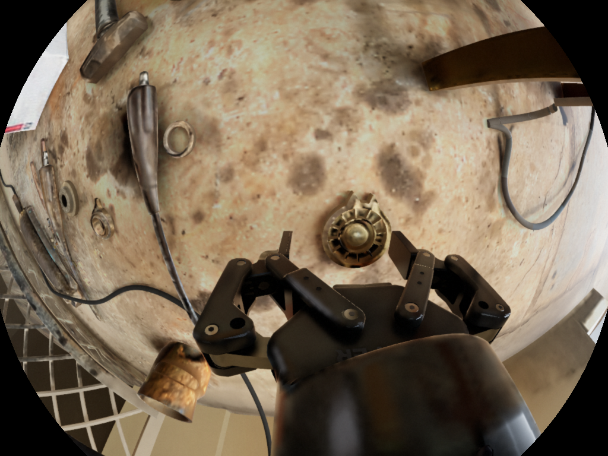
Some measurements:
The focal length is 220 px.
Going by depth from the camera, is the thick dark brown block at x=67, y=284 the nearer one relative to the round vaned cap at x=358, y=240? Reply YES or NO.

NO

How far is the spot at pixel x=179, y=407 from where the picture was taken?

176 millimeters

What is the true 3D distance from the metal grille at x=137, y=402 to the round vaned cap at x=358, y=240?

584 millimeters

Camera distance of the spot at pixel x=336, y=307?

76 millimeters

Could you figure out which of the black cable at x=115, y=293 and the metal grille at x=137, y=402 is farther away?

the metal grille

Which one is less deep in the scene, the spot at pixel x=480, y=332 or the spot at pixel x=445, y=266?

the spot at pixel x=480, y=332

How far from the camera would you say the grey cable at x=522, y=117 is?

126 millimeters

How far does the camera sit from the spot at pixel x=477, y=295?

77 millimeters

